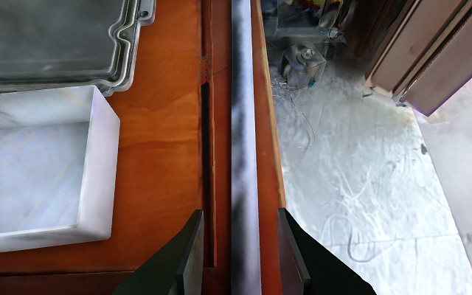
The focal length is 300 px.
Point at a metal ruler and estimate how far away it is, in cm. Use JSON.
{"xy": [249, 226], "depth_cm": 21.8}
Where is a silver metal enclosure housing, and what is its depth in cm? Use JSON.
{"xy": [144, 14], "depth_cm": 28.8}
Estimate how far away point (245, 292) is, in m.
0.200
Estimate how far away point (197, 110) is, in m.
0.273
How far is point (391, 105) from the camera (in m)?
0.763
